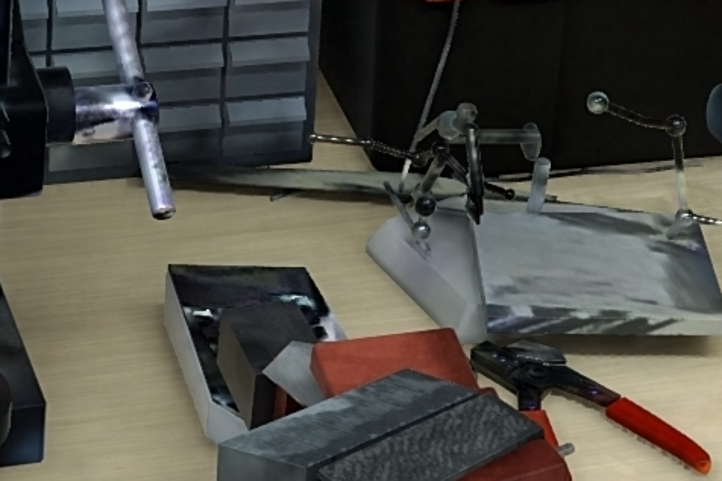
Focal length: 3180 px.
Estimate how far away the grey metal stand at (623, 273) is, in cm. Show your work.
Physical size ≈ 15.8 cm
Endpoints: (476, 272), (715, 274)
Size in pixels = sqrt((715 - 476)^2 + (274 - 272)^2) = 239 px
Distance from the camera = focal length * physical size / size in pixels = 3180 * 15.8 / 239 = 210.2 cm
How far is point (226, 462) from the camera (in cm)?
164.9
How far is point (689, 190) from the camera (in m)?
2.277
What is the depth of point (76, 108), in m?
1.790
